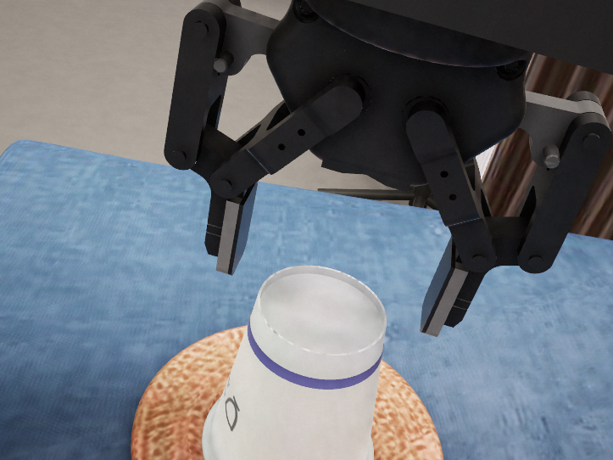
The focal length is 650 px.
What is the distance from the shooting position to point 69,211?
1.467ft

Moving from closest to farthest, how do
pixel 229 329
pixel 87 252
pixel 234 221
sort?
pixel 234 221, pixel 229 329, pixel 87 252

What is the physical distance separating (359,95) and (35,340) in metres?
0.24

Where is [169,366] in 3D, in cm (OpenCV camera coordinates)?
(-7.3, 7.2, 34.8)

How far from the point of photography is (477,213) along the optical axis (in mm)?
216

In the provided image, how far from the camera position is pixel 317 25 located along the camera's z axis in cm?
19.8

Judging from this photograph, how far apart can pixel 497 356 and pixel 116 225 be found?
0.869 ft

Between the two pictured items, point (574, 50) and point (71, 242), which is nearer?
point (574, 50)

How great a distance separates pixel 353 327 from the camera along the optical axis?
0.27 metres

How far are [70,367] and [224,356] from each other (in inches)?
3.15

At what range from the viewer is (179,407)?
0.33m

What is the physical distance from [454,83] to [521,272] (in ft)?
1.06

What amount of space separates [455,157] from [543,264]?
0.178ft

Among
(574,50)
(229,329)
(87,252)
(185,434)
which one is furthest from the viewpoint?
(87,252)

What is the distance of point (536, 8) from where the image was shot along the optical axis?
0.392 feet

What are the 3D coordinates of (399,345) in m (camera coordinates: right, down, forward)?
(0.057, 0.071, 0.402)

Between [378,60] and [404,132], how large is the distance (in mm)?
25

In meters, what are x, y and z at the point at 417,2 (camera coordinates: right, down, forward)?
(0.021, -0.043, 0.123)

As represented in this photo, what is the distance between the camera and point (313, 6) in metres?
0.18

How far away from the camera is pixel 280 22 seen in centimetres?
20.5

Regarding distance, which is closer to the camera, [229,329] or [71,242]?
[229,329]

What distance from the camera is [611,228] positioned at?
2.250ft

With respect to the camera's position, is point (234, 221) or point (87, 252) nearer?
point (234, 221)
